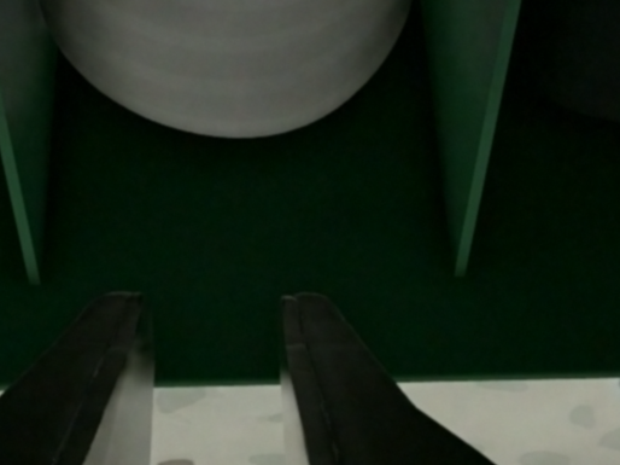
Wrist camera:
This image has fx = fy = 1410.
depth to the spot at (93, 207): 20.4 centimetres
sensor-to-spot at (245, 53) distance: 18.1 centimetres
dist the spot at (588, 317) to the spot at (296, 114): 4.9 centimetres
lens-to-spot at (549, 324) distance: 19.7 centimetres
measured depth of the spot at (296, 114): 19.2 centimetres
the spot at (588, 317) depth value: 19.8 centimetres
